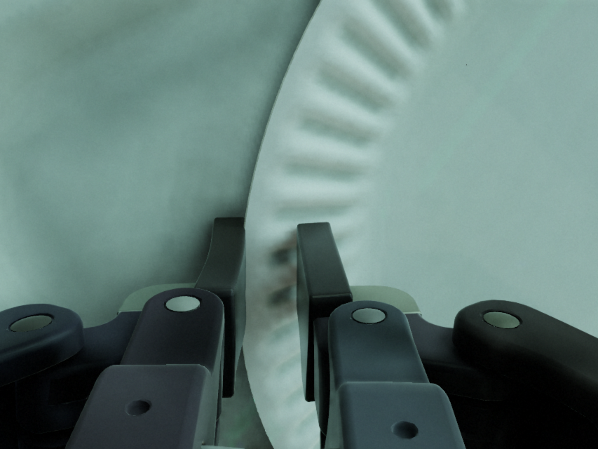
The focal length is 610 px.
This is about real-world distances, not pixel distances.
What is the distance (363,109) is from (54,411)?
8.7cm

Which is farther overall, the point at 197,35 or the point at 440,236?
the point at 440,236

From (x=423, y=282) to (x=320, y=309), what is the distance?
0.073 metres

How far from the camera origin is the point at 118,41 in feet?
0.366

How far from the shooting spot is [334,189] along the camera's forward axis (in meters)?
0.136

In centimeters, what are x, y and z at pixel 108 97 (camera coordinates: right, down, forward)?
(-3.6, -2.4, 11.4)

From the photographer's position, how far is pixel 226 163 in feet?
0.425

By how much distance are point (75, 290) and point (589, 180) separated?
14.6 centimetres

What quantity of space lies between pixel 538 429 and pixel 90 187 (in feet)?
0.292

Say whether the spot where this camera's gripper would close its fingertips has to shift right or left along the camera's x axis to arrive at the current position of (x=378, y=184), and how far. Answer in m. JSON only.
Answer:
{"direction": "right", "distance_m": 0.025}

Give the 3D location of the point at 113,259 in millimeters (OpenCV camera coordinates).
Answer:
(-38, 7, 124)

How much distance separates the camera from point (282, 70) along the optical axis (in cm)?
12.9

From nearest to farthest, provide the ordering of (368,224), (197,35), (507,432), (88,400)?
1. (88,400)
2. (507,432)
3. (197,35)
4. (368,224)

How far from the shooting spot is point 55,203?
0.115 meters

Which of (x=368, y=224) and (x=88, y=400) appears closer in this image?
(x=88, y=400)

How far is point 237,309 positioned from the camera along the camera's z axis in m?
0.106

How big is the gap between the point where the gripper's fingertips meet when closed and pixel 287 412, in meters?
0.039

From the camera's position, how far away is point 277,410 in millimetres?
146

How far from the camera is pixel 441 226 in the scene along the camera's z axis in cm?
16.1

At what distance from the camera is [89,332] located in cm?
9.0

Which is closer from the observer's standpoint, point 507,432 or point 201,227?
point 507,432

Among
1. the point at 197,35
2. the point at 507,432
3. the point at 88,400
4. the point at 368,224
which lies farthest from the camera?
the point at 368,224

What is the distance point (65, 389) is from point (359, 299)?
49 millimetres

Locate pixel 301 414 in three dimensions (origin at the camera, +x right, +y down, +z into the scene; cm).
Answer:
(0.1, 4.7, 15.0)

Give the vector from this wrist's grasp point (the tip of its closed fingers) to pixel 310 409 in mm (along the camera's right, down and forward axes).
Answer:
(9, 37, 16)

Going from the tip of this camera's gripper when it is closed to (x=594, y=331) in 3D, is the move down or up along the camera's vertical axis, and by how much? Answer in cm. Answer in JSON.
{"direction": "down", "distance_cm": 2.7}

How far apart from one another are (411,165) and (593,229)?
76mm
